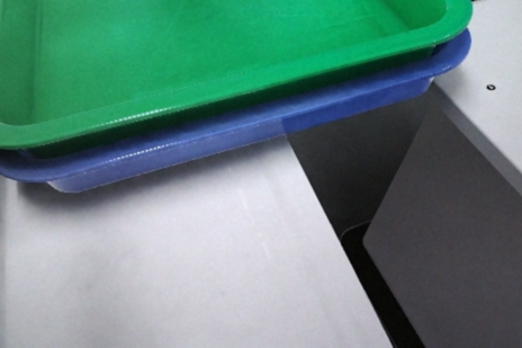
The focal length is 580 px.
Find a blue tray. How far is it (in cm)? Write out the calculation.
Position in the image: (266, 126)
Opposite edges: (9, 178), (464, 59)
Apparent span = sqrt((464 - 9)^2 + (178 - 59)^2) = 470 px
True span: about 22.2 cm
Depth = focal length * true span / apparent span = 580 * 22.2 / 470 = 27.4 cm
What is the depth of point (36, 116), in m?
0.303
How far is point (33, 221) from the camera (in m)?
0.284
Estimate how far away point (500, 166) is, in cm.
30.0
